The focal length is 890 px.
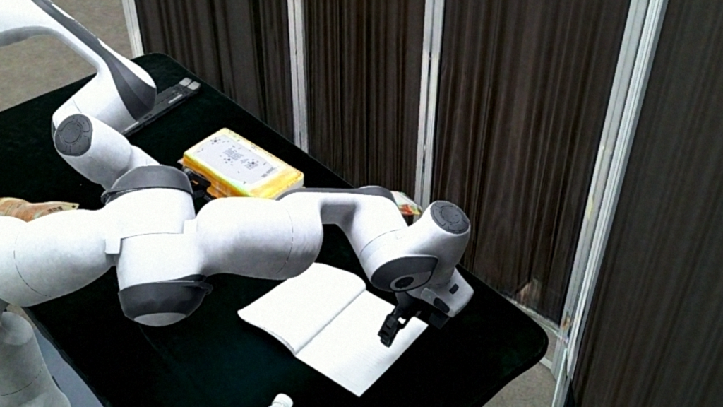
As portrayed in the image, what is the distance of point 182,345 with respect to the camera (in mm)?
1671

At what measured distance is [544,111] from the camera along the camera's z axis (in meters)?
2.100

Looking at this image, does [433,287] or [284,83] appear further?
[284,83]

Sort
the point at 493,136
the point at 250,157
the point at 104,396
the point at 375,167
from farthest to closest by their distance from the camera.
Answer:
the point at 375,167 → the point at 493,136 → the point at 250,157 → the point at 104,396

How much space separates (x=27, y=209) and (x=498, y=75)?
1.125 metres

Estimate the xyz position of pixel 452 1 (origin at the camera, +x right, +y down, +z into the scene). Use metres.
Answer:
(0.220, -0.486, 2.146)

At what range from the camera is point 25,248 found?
3.799 feet

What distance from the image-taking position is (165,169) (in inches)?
47.11

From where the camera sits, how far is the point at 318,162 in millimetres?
2088

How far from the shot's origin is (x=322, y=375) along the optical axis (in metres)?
1.618

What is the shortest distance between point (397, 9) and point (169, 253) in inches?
52.16

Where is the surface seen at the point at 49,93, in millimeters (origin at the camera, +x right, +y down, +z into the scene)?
(-807, -284, 2304)

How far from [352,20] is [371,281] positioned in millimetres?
1225

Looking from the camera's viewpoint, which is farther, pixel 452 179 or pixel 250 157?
pixel 452 179

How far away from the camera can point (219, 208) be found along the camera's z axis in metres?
1.162

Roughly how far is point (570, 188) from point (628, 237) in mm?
802

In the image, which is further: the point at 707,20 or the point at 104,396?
the point at 104,396

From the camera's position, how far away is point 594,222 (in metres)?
2.115

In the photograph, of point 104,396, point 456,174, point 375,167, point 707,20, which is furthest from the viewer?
point 375,167

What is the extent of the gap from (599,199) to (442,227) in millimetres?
812

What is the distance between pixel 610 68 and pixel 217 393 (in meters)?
1.059

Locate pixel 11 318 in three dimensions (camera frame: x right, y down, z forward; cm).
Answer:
(-55.2, 18.1, 140.5)

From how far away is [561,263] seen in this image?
90.77 inches
